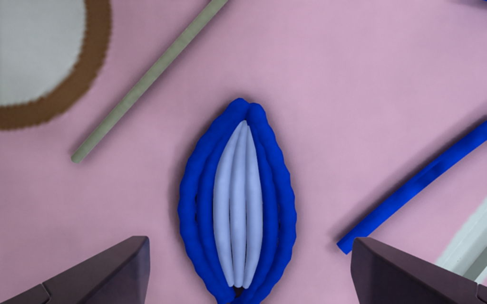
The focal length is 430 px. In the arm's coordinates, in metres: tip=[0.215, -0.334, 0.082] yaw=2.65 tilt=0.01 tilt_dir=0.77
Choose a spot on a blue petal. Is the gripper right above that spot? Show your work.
Blue petal: pixel (249, 145)
Spot straight below the gripper: (245, 207)
Error right in the picture ≈ 0.001 m
Error up in the picture ≈ 0.022 m
Picture right, in the arm's axes = (cos(yaw), sin(yaw)) = (cos(2.65), sin(2.65)) = (-0.882, 0.472)
Picture up, in the arm's axes = (-sin(yaw), cos(yaw)) = (-0.472, -0.882)
Move = error right × picture right + error up × picture up = 0.001 × (-0.882, 0.472) + 0.022 × (-0.472, -0.882) = (-0.011, -0.019) m
Goal = tip + move = (0.215, -0.334) + (-0.011, -0.019) = (0.204, -0.353) m
Length of the move = √((-0.011)² + (-0.019)²) = 0.022 m
Lined up (within 0.02 m)? 0.022 ≥ 0.02, so no
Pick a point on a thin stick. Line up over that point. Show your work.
Thin stick: pixel (180, 44)
Spot straight below the gripper: (245, 207)
Error right in the picture ≈ -0.021 m
Error up in the picture ≈ 0.052 m
Picture right, in the arm's axes = (cos(yaw), sin(yaw)) = (cos(2.65), sin(2.65)) = (-0.882, 0.472)
Picture up, in the arm's axes = (-sin(yaw), cos(yaw)) = (-0.472, -0.882)
Move = error right × picture right + error up × picture up = -0.021 × (-0.882, 0.472) + 0.052 × (-0.472, -0.882) = (-0.006, -0.056) m
Goal = tip + move = (0.215, -0.334) + (-0.006, -0.056) = (0.209, -0.390) m
Length of the move = √((-0.006)² + (-0.056)²) = 0.056 m
Already lined up (within 0.02 m)? 0.056 ≥ 0.02, so no
